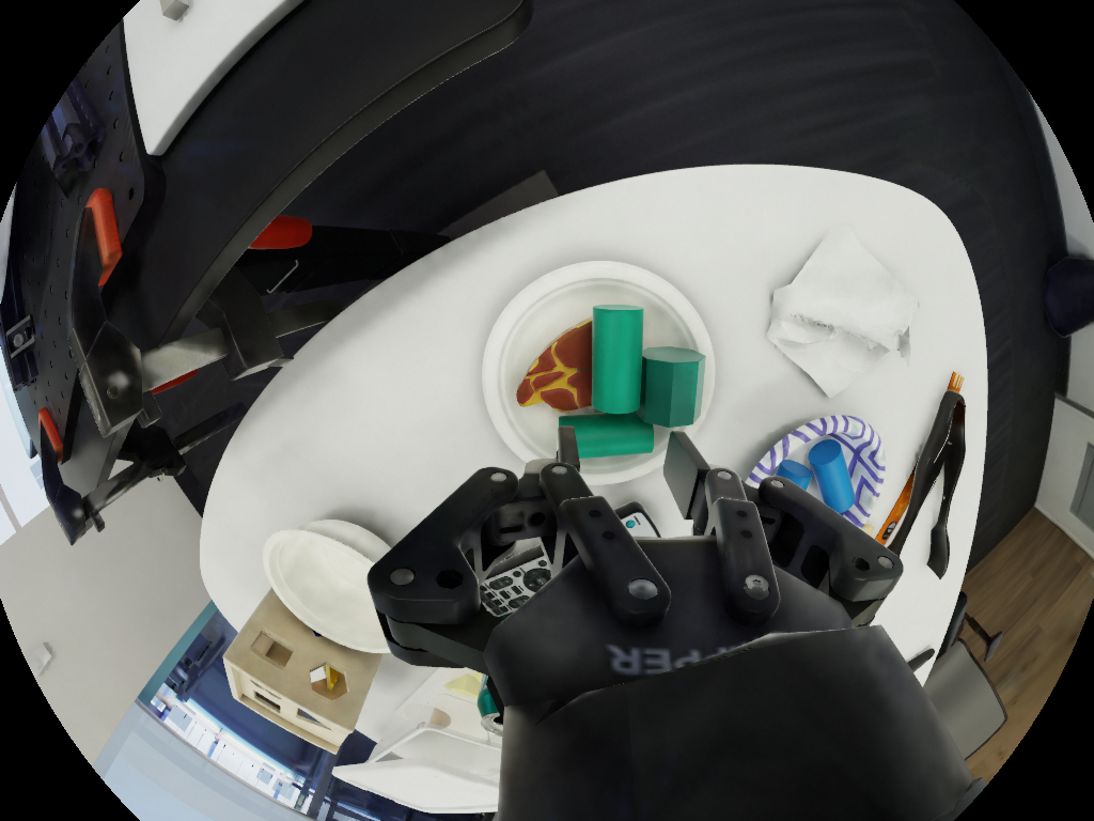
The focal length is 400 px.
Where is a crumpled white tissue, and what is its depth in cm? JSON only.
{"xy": [872, 307], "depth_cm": 20.4}
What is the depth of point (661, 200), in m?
0.221
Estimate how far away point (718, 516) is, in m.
0.096
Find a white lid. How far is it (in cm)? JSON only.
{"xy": [440, 789], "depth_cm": 34.7}
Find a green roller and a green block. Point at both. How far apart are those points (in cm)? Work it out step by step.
Green roller: pixel (612, 389), depth ≈ 22.3 cm
Green block: pixel (676, 377), depth ≈ 21.7 cm
Difference in the image plane ≈ 3.7 cm
Depth difference = 22.3 − 21.7 = 0.6 cm
Total distance = √(difference in the image plane² + depth difference²) = √(3.7² + 0.6²) = 3.7 cm
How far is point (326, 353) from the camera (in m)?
0.267
